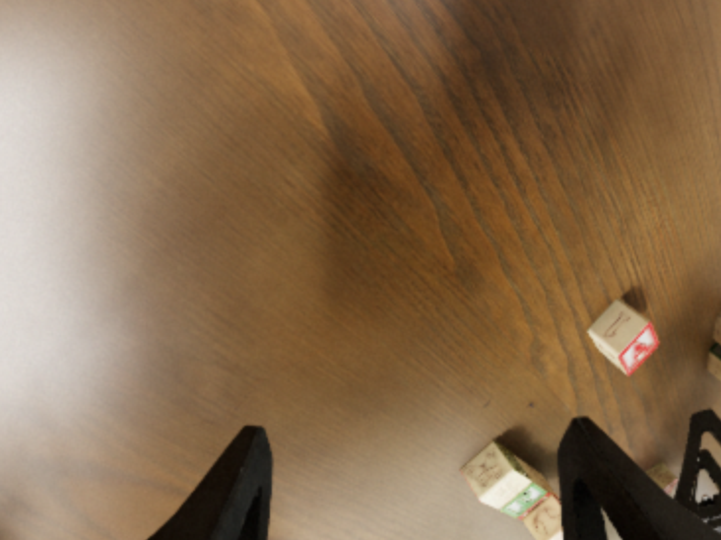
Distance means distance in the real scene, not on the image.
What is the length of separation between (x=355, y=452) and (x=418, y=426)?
0.04m

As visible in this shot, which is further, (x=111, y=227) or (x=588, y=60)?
(x=588, y=60)

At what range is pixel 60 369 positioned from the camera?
0.590 ft

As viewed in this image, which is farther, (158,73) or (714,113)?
(714,113)

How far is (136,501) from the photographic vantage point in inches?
8.88

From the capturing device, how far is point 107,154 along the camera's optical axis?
152 millimetres

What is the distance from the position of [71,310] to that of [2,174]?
61mm

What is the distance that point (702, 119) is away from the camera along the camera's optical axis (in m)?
0.23

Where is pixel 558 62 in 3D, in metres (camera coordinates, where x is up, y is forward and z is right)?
(0.094, 0.189, 0.087)

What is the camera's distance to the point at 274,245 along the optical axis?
0.619ft

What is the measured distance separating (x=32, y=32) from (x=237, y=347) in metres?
0.15

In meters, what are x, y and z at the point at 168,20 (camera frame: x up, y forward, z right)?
(0.084, 0.139, -0.065)

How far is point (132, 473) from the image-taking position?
0.710 ft

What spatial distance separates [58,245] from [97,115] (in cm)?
5.2

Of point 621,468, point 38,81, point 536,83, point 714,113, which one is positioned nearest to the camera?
point 621,468

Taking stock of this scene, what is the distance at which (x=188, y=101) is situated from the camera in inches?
6.06

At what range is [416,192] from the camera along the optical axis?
0.20m

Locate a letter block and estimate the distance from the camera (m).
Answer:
[613,326], 0.263 m
